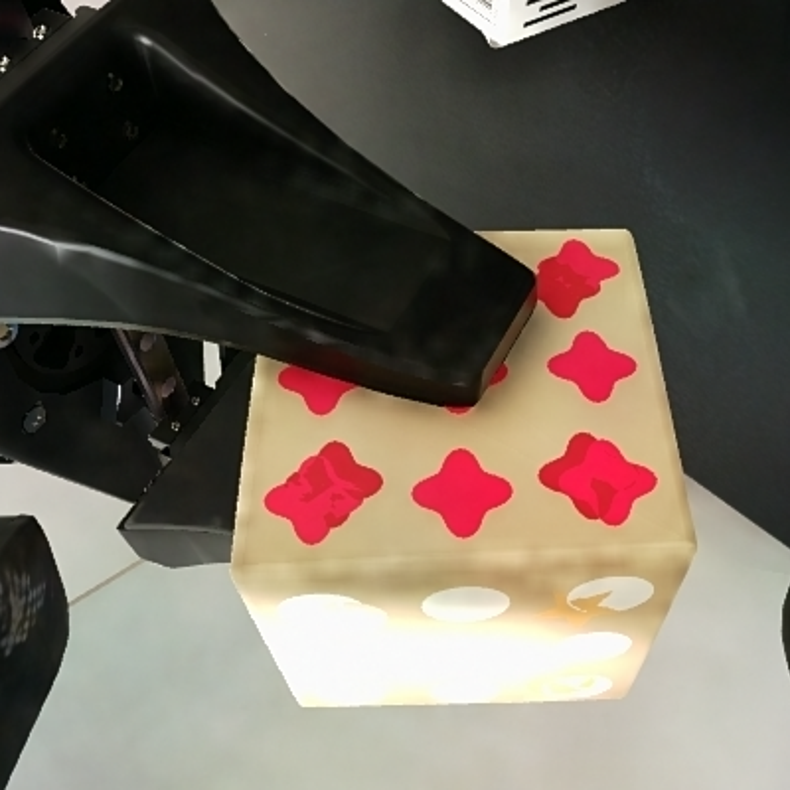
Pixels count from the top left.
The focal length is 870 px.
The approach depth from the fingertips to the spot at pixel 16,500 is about 0.239 m.
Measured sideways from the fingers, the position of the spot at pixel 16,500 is 0.216 m left.
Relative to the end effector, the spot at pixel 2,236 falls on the left.
